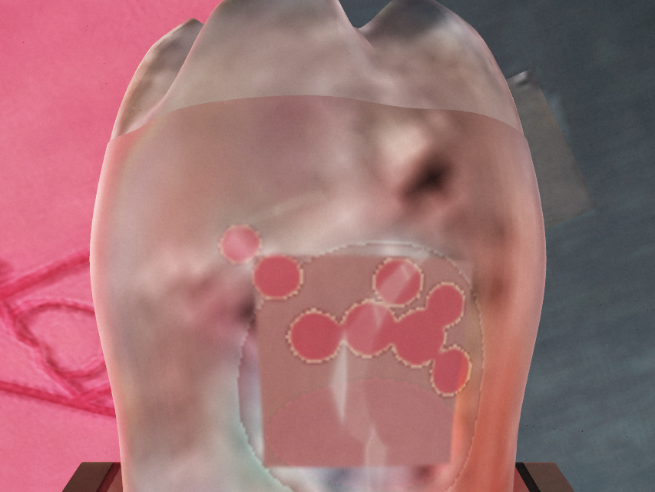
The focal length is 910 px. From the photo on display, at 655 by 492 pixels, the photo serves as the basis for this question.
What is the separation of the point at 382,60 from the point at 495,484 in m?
0.059

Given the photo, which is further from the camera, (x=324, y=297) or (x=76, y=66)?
(x=76, y=66)

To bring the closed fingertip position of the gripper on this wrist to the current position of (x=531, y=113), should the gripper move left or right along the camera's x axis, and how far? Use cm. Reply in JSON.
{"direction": "right", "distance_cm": 5.9}

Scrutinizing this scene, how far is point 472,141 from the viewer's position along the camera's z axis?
0.385 ft

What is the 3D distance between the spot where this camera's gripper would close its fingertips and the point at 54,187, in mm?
151

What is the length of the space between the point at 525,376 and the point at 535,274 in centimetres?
1.5

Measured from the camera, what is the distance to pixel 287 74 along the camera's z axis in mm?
114

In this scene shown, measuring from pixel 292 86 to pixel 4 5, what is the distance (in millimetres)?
147

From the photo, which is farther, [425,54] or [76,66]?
[76,66]

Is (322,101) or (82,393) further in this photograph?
(82,393)

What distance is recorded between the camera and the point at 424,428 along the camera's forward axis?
112 millimetres

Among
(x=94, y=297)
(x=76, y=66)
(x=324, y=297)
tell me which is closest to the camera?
(x=324, y=297)

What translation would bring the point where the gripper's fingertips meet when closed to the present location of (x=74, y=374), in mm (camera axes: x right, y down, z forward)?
(-83, -2, 155)

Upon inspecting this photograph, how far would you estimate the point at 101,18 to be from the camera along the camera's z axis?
234mm

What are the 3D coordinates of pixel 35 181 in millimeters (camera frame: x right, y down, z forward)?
(-84, -18, 260)

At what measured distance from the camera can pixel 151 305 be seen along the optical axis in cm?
11.5

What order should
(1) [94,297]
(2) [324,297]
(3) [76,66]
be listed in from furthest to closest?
(3) [76,66] → (1) [94,297] → (2) [324,297]

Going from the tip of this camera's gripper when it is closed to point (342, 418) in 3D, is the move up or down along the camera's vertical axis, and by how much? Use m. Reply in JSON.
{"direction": "up", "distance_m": 0.024}

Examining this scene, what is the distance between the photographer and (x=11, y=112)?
0.813 feet

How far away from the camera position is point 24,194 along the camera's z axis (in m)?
0.263

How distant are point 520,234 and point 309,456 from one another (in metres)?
0.040

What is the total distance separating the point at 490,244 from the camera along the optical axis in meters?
0.116

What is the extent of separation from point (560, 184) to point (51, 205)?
149 millimetres

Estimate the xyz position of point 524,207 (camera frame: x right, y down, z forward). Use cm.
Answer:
(2.6, -0.5, 12.3)

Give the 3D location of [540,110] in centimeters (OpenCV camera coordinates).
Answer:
(6.0, -3.8, 25.6)

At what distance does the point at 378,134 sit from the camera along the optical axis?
0.111 metres
